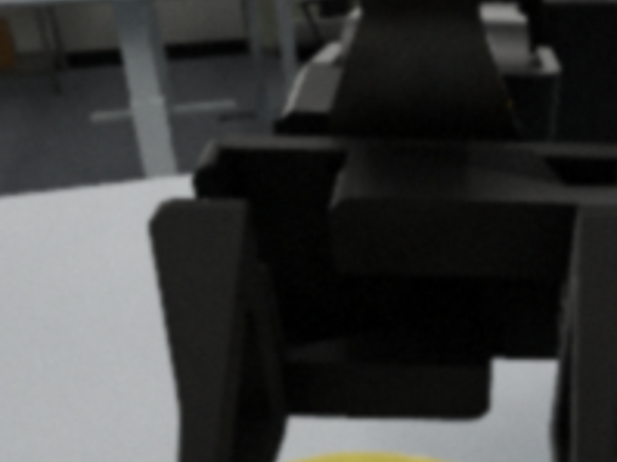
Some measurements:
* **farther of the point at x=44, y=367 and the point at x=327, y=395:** The point at x=44, y=367
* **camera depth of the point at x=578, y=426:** 13.2 cm
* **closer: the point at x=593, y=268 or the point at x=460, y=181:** The point at x=593, y=268
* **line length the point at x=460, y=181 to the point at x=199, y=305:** 6.1 cm
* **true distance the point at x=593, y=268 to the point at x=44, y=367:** 50.5 cm
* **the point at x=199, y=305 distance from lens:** 15.8 cm
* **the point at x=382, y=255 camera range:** 17.6 cm
